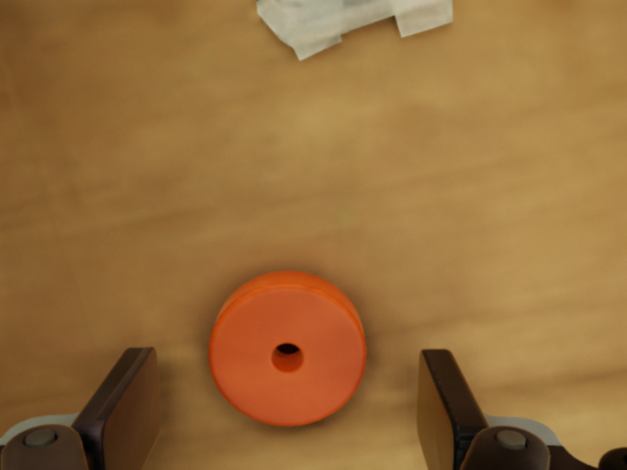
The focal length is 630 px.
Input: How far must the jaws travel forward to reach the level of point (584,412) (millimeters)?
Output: 6 millimeters forward.
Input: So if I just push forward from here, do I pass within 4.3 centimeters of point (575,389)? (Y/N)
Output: N
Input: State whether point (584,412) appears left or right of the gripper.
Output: Right, I think.
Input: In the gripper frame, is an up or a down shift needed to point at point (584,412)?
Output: It's down.
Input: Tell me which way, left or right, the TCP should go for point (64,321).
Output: The answer is left.
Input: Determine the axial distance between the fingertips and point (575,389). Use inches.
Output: About 0.2 inches.
